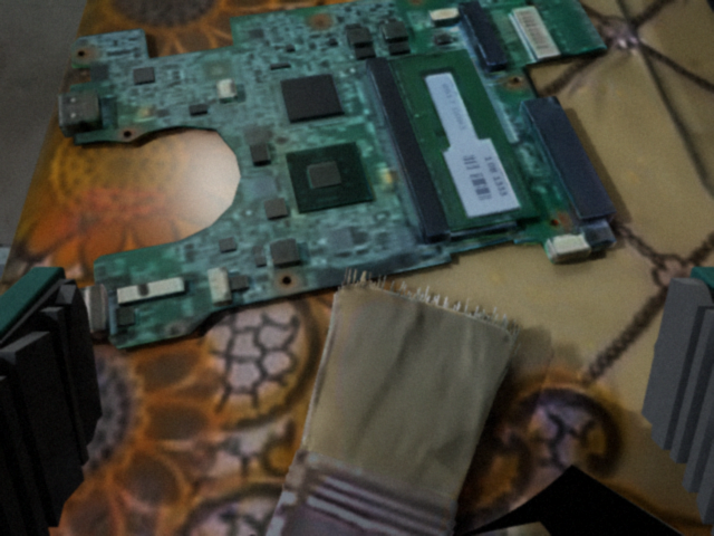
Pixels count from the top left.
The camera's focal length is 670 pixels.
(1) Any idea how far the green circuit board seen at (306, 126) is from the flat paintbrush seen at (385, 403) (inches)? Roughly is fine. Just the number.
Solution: 4
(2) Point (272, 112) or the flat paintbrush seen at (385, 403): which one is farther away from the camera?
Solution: point (272, 112)
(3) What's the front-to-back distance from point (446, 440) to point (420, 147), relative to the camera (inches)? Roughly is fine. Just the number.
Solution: 2
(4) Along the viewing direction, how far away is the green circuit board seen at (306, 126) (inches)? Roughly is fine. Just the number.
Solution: 8
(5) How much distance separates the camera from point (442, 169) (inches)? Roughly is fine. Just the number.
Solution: 8
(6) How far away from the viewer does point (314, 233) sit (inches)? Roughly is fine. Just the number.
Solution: 8
